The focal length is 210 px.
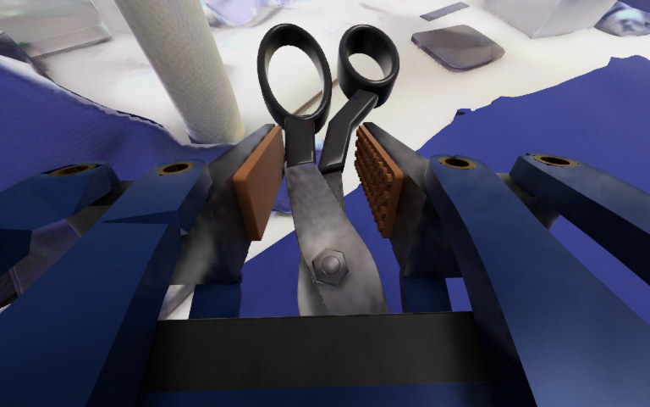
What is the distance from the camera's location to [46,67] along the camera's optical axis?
38.1 centimetres

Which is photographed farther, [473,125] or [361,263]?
[473,125]

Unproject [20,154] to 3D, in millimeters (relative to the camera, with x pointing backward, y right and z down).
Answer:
(-187, -278, -44)

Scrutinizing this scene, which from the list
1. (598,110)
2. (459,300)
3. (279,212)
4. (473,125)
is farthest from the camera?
(598,110)

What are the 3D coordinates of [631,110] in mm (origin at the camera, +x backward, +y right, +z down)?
(-330, 494, -149)

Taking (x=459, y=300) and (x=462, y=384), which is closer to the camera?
(x=462, y=384)

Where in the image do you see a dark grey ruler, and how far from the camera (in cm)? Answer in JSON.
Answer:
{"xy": [429, 16], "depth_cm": 49.5}

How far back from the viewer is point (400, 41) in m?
0.441

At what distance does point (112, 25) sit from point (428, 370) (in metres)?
0.783

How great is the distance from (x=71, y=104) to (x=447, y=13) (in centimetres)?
73.4

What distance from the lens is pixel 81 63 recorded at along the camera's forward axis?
1.274ft

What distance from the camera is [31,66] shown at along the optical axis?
0.285 metres

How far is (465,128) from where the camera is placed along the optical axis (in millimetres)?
289

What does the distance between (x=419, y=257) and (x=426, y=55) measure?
1.694ft

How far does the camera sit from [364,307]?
6.8cm

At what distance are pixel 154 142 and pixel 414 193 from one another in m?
0.295

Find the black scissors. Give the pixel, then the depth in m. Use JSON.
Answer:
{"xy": [325, 259], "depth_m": 0.066}

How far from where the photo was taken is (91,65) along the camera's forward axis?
1.262 feet

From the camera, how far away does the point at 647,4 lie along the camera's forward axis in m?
0.347
